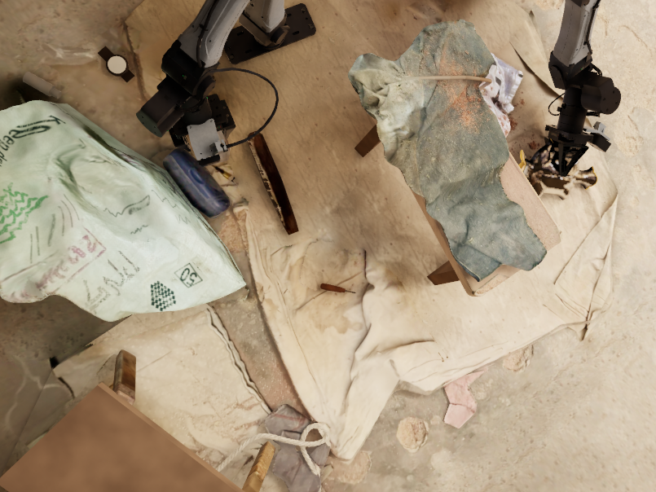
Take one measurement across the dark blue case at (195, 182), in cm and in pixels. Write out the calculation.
True size ~ 16.0 cm
Edge pixels: (171, 151), (220, 214)
Apparent size = sqrt((220 - 171)**2 + (214 - 151)**2) = 80 px
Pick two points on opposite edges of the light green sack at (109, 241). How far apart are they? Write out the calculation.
True size ~ 38.1 cm
Edge pixels: (109, 134), (109, 321)
Apparent size = 321 - 134 = 187 px
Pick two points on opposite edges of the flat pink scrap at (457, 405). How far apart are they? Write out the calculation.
True size ~ 11.9 cm
Edge pixels: (453, 426), (464, 375)
Apparent size = sqrt((464 - 453)**2 + (426 - 375)**2) = 52 px
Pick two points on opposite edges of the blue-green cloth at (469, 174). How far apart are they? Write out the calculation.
True size ~ 45.0 cm
Edge pixels: (410, 45), (512, 267)
Apparent size = sqrt((512 - 410)**2 + (267 - 45)**2) = 244 px
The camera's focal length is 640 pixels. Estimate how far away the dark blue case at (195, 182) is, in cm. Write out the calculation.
Distance = focal length * true size / apparent size = 640 * 16.0 / 80 = 128.0 cm
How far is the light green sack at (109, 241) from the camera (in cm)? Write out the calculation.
Distance = focal length * true size / apparent size = 640 * 38.1 / 187 = 130.4 cm
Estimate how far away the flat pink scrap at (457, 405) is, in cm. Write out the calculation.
Distance = focal length * true size / apparent size = 640 * 11.9 / 52 = 146.5 cm
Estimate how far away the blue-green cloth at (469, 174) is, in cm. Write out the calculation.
Distance = focal length * true size / apparent size = 640 * 45.0 / 244 = 118.0 cm
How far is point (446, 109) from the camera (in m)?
1.189
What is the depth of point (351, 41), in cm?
141.9
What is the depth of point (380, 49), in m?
1.432
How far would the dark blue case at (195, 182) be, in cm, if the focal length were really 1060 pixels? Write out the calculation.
Distance = focal length * true size / apparent size = 1060 * 16.0 / 80 = 212.0 cm
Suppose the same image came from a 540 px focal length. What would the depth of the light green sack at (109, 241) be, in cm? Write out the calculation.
Distance = focal length * true size / apparent size = 540 * 38.1 / 187 = 110.0 cm
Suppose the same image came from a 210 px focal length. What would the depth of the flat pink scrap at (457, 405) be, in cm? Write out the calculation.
Distance = focal length * true size / apparent size = 210 * 11.9 / 52 = 48.1 cm
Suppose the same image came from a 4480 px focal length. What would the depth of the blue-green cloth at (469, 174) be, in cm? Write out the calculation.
Distance = focal length * true size / apparent size = 4480 * 45.0 / 244 = 826.2 cm
